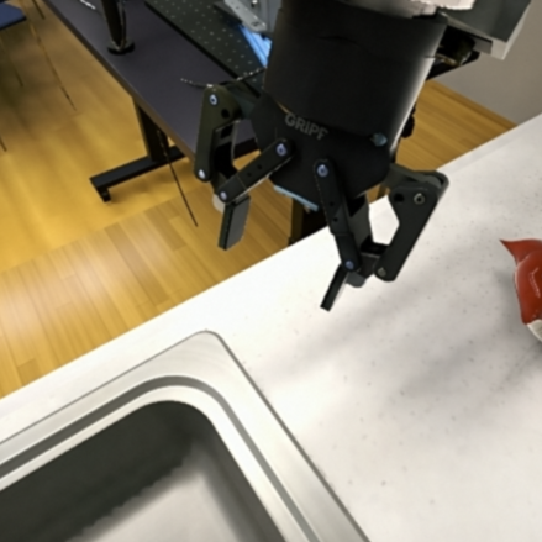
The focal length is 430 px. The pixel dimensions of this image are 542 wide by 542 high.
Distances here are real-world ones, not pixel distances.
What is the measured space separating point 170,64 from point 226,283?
1.524ft

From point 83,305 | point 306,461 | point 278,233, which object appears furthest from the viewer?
point 278,233

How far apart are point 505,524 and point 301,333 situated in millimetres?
226

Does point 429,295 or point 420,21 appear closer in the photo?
point 420,21

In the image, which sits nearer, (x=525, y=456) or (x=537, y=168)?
(x=525, y=456)

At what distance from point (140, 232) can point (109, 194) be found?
0.796 ft

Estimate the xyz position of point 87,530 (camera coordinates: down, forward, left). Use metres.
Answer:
(0.263, 0.427, 0.187)

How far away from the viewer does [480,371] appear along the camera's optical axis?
16.16 inches

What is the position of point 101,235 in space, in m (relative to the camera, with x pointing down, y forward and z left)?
(-0.139, 1.701, 0.669)

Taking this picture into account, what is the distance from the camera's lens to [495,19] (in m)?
0.225

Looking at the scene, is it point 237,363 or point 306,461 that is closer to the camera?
point 306,461

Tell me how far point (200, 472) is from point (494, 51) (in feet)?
1.475

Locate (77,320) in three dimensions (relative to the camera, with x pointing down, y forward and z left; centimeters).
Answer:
(16.9, 144.7, 65.6)

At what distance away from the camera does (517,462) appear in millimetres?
357

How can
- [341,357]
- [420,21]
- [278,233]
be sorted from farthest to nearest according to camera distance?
[278,233] → [341,357] → [420,21]

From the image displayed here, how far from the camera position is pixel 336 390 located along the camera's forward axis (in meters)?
0.398

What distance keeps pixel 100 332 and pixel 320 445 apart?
121.4 cm

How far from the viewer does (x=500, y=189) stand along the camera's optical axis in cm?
57.7

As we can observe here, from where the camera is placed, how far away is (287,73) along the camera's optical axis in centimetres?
19.4

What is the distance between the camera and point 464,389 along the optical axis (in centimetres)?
39.8

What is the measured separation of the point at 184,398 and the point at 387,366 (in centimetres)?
19.4

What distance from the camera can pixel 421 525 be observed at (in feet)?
1.075

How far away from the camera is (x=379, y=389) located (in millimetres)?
398
